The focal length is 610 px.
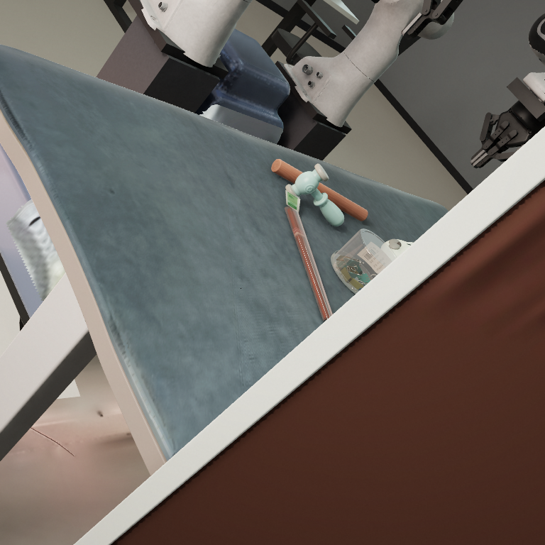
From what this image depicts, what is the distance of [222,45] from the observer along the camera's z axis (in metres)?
1.189

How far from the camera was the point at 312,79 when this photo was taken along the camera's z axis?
1.546 m

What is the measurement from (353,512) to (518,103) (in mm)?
1034

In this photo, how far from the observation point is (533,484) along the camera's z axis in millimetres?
345

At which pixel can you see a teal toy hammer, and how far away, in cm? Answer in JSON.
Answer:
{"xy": [304, 179], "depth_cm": 103.5}

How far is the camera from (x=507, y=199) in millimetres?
342

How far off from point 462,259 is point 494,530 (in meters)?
0.160

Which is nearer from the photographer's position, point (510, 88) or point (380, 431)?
point (380, 431)

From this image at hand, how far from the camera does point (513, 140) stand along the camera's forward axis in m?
1.228

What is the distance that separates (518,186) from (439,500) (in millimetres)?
193

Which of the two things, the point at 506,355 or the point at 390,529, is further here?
the point at 390,529

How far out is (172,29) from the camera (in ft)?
3.701

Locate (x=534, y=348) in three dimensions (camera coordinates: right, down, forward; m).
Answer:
(0.146, 0.043, 0.342)

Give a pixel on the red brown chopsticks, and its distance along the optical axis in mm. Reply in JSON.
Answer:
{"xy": [314, 274], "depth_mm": 898}

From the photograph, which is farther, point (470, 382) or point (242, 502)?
point (242, 502)

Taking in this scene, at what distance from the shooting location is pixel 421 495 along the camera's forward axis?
0.380 meters

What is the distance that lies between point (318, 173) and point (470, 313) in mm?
696

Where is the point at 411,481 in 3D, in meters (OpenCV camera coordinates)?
(0.087, 0.131, 0.383)

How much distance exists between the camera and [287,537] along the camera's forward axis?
433mm
